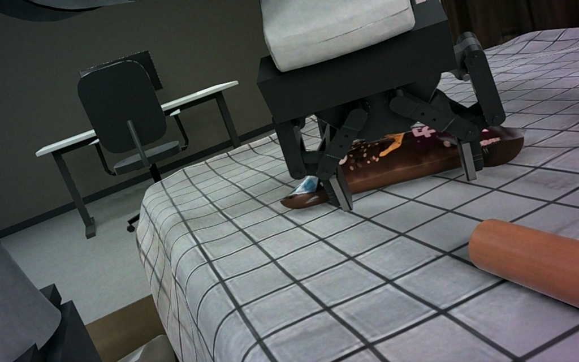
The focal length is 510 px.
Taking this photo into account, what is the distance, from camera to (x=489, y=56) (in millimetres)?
896

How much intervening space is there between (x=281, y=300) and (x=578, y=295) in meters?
0.15

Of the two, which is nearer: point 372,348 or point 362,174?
point 372,348

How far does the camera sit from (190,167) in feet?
2.63

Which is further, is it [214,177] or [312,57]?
[214,177]

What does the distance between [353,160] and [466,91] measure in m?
0.34

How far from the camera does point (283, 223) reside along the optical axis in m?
0.43

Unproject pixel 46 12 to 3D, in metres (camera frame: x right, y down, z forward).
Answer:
(-0.115, -0.080, 0.243)

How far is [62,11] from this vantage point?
242mm

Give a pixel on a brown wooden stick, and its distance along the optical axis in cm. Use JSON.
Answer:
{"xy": [492, 249], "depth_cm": 23.4}

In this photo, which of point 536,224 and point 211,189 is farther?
point 211,189

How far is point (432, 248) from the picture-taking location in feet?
0.98

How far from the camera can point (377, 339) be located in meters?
0.23

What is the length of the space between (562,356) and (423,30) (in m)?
0.14

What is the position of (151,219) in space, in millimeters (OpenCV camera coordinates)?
(-171, 48, 639)

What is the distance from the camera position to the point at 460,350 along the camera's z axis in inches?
8.09

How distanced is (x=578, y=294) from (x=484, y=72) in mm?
157

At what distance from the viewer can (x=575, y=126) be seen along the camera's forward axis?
421 millimetres
